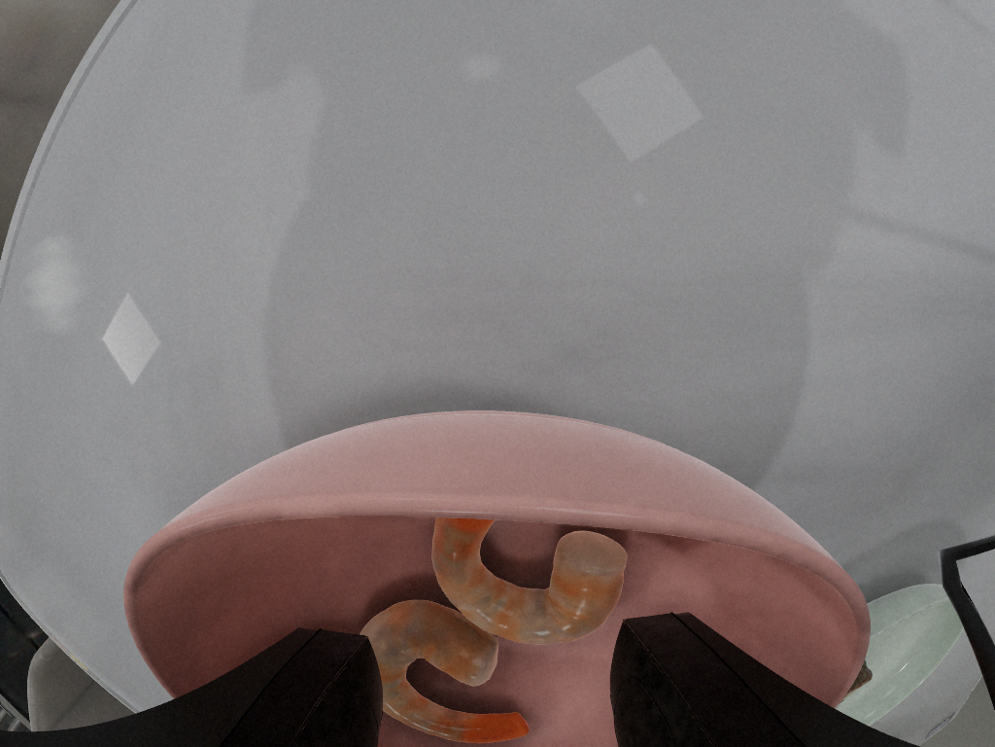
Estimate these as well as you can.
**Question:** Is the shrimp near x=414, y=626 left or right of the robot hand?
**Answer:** left

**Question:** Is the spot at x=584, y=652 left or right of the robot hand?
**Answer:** right

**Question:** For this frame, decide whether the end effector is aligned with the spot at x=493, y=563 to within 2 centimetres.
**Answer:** Yes

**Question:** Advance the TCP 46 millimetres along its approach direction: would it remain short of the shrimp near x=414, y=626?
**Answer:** No

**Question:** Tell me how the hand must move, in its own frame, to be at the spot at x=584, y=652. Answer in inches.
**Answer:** 1.0 right; 1.0 down; 1.4 forward

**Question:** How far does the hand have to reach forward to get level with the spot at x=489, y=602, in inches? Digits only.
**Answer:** 0.8

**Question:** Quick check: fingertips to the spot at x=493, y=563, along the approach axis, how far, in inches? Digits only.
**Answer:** 1.2

